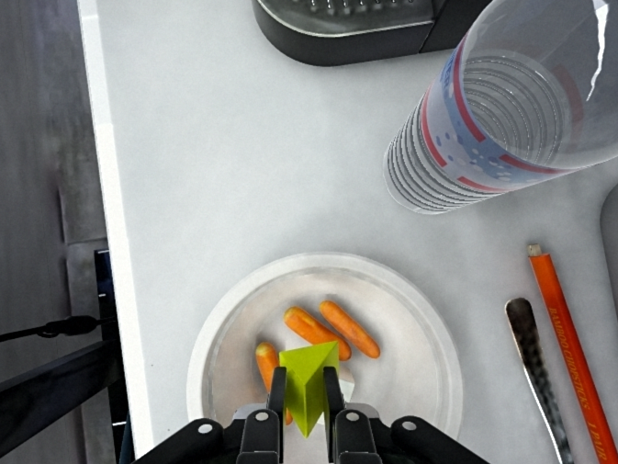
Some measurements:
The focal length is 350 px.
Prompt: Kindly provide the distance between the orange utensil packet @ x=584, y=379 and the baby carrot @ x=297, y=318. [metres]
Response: 0.197 m.

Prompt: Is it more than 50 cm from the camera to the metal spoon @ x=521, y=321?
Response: No.

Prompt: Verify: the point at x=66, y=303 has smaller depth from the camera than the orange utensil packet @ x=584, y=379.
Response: No.

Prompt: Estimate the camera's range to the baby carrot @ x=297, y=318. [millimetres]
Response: 234 mm.

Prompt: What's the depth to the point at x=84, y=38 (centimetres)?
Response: 26.6 cm.

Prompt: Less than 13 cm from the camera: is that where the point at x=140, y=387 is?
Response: No.

